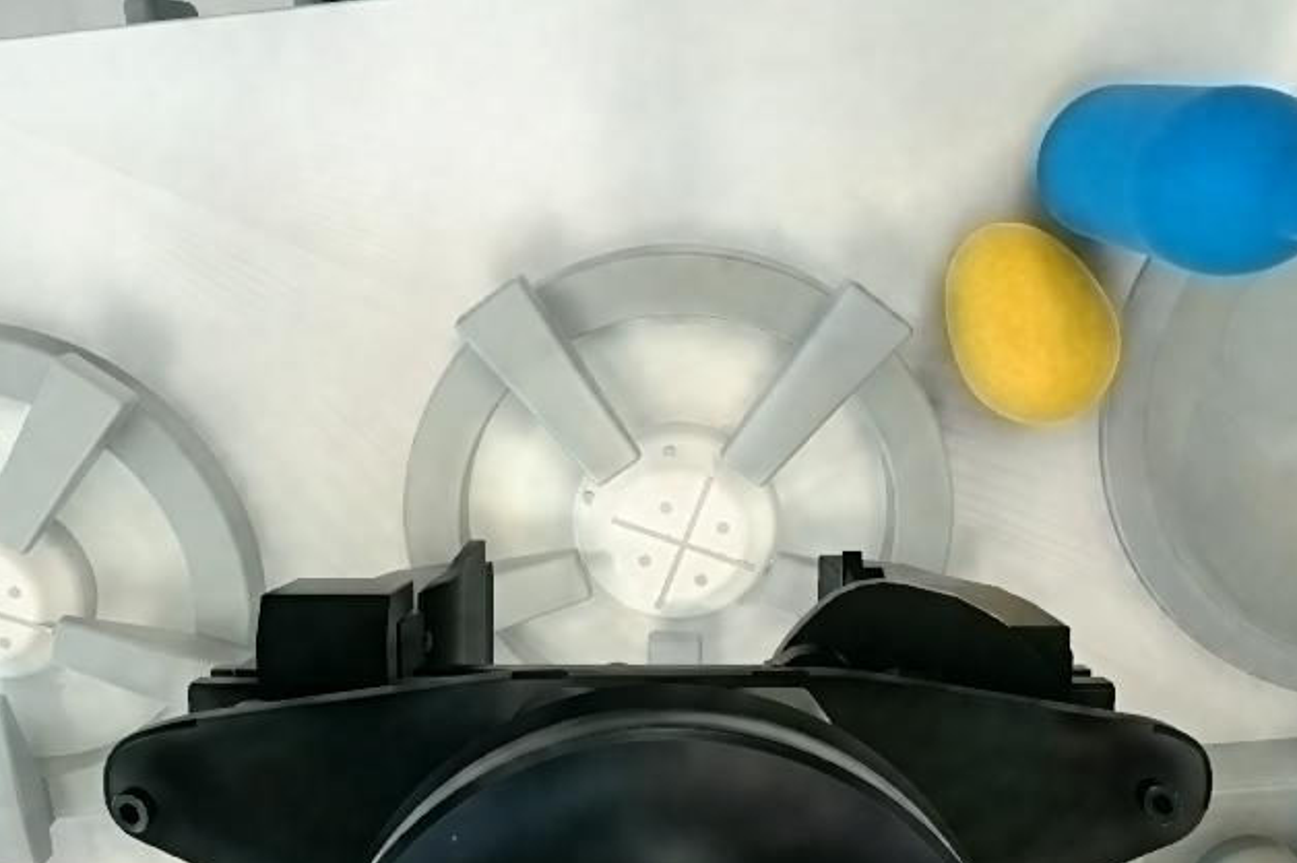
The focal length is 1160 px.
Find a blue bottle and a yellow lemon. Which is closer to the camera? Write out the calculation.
Blue bottle: at (1207, 162), depth ≈ 18.4 cm
Yellow lemon: at (1056, 343), depth ≈ 23.2 cm
Depths: 18.4 < 23.2
Closer to the camera: blue bottle
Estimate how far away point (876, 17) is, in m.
0.244
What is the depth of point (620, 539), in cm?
26.8
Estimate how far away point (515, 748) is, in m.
0.062
